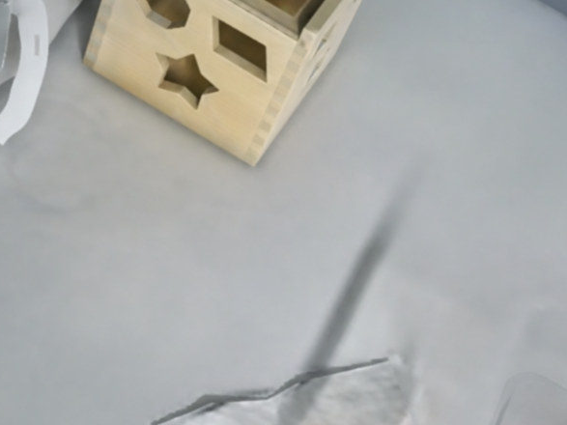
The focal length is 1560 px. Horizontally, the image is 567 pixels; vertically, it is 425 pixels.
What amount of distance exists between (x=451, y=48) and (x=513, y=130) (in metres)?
0.085

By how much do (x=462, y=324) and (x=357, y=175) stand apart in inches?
5.23

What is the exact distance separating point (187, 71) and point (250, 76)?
95 millimetres

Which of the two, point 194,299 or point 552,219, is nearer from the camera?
point 194,299

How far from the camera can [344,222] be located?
3.545 feet

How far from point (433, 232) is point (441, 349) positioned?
96 millimetres

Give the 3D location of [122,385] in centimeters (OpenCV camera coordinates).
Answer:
(-9.8, 10.5, 95.6)

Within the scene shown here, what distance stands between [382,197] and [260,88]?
0.134 meters

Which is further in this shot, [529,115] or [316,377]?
[529,115]

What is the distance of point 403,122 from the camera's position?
3.780 ft

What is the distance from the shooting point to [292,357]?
100.4 centimetres

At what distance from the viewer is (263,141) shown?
106.1 cm

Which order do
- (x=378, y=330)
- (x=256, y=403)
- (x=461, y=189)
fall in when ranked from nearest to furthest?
(x=256, y=403) → (x=378, y=330) → (x=461, y=189)

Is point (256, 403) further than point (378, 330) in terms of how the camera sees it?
No

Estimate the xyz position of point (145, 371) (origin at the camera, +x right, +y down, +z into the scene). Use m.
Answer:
(-0.085, 0.098, 0.966)

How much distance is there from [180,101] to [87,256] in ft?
0.447

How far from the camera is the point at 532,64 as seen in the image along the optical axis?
123.1 cm

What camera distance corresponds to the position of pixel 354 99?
1.151m

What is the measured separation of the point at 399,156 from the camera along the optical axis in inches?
44.53

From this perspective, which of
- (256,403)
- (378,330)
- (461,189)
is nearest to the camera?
(256,403)

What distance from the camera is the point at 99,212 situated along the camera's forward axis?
1.024m

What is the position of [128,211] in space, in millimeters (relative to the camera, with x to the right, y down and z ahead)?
(-101, -1, 1032)

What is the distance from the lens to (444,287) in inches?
42.29
